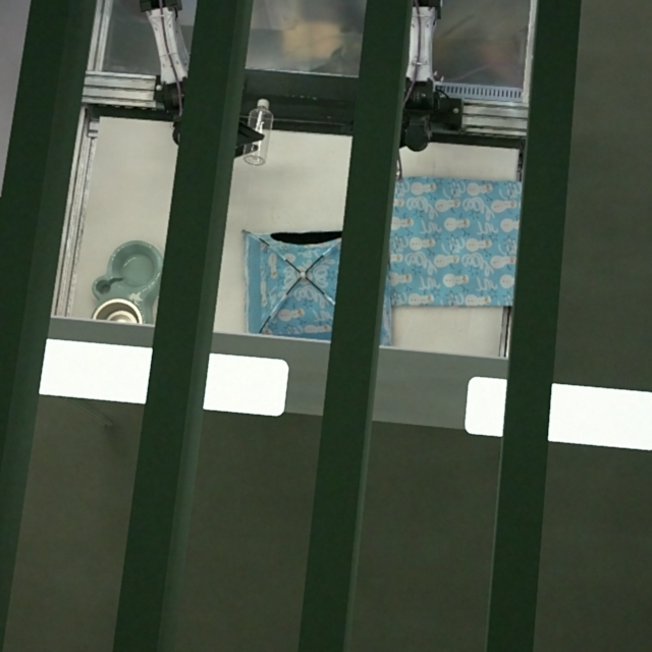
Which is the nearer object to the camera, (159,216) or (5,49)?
(5,49)

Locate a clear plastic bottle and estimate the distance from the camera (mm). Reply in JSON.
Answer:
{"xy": [256, 120], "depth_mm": 3672}

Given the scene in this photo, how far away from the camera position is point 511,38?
3945 millimetres

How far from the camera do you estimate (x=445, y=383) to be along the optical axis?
3.177 metres

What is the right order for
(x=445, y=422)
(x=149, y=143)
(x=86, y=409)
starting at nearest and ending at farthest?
(x=445, y=422), (x=149, y=143), (x=86, y=409)

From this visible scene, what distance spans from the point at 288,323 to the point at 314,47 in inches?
32.20

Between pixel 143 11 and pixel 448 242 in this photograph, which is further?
pixel 448 242

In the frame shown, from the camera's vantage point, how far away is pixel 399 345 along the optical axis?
12.465 feet

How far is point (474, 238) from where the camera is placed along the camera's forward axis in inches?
151.05

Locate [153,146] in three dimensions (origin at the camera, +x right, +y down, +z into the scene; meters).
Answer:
(-0.457, -0.476, 3.964)

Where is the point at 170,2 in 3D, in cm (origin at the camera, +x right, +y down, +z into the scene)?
(-37.0, -77.1, 356.7)

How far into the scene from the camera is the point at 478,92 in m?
3.938

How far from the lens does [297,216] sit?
12.769 ft

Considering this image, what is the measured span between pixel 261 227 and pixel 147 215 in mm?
304

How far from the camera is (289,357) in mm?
3071

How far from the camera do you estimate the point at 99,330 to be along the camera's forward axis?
3013 millimetres

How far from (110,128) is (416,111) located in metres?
0.895

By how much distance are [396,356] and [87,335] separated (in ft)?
2.136

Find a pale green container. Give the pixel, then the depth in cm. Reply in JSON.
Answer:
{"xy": [140, 258], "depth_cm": 389.0}
